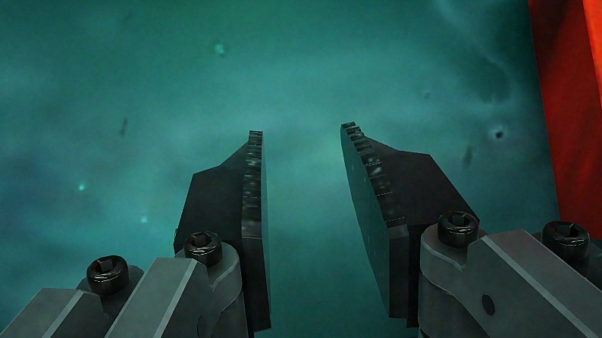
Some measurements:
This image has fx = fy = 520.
<question>Going 4 centimeters along the direction the fingers point: short of point <557, 170> still?</question>
<answer>yes</answer>
<question>Exercise: find the lateral displacement from the fingertips to point <596, 142>.</question>
<answer>right: 13.1 centimeters</answer>
<question>How far should the end effector advance along its axis to be level with point <596, 142>?</question>
<answer>7.4 centimeters</answer>
